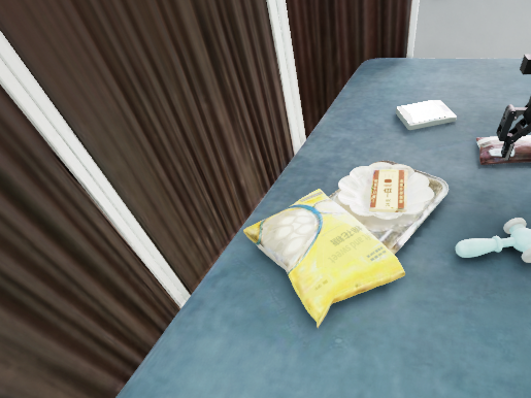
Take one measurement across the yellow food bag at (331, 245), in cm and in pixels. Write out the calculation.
Real span: about 14.9 cm
Opposite edges: (289, 279), (360, 223)
Span in the image = sqrt((360 - 289)^2 + (279 - 223)^2) = 90 px
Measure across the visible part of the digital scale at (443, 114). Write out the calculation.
Real span: about 13.0 cm
Opposite edges: (400, 119), (449, 109)
Span in the image = sqrt((449 - 400)^2 + (119 - 109)^2) = 50 px
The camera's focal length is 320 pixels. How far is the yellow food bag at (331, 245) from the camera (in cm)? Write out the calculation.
Distance = focal length * real span / span in the image = 320 * 14.9 / 90 = 53.0 cm
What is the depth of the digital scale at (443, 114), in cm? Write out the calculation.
Distance = focal length * real span / span in the image = 320 * 13.0 / 50 = 83.2 cm
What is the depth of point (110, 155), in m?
0.640
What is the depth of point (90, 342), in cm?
67.5
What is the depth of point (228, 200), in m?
0.921
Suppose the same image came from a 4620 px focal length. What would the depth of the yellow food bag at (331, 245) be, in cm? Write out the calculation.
Distance = focal length * real span / span in the image = 4620 * 14.9 / 90 = 764.9 cm
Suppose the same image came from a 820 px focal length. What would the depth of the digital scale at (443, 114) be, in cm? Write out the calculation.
Distance = focal length * real span / span in the image = 820 * 13.0 / 50 = 213.2 cm
